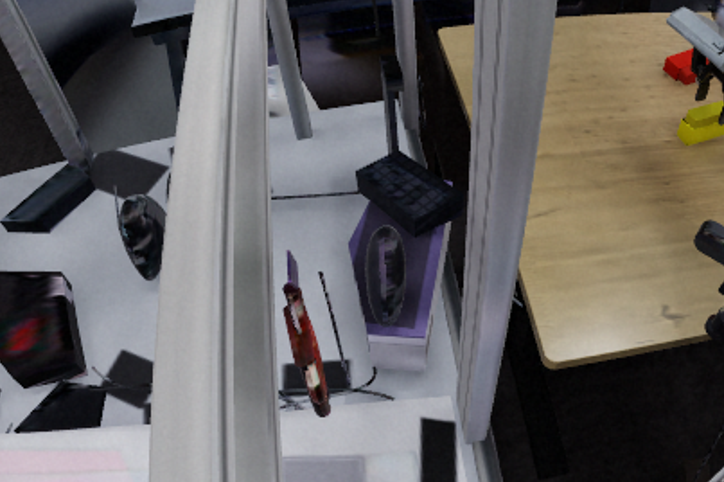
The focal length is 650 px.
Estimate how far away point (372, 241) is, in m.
0.867
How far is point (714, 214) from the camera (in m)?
0.920
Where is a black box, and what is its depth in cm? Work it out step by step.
Location: (388, 187)
Opposite edges: (372, 162), (447, 222)
Apparent span = √((447 − 372)² + (222 − 162)²) = 96 px
Real span ≈ 14.8 cm
Distance from the camera = focal length × real span / apparent span = 650 × 14.8 / 96 = 100.2 cm
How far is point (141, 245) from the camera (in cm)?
100.2
